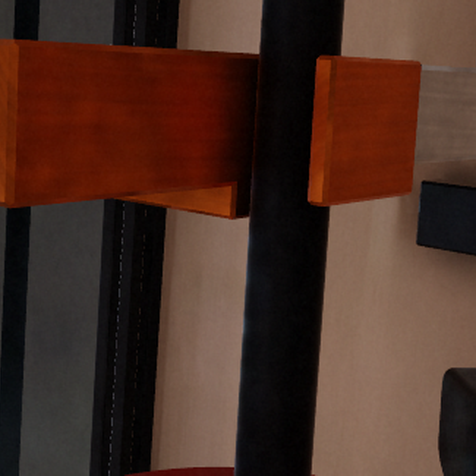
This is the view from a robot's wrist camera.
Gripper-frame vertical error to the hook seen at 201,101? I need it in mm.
up by 26 mm
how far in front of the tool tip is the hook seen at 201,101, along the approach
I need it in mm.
around 42 mm
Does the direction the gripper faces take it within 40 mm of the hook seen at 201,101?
yes
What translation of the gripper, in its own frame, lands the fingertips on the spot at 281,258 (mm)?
right by 17 mm, up by 3 mm, forward by 40 mm
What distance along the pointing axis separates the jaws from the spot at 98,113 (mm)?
around 27 mm
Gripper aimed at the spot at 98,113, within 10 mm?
no
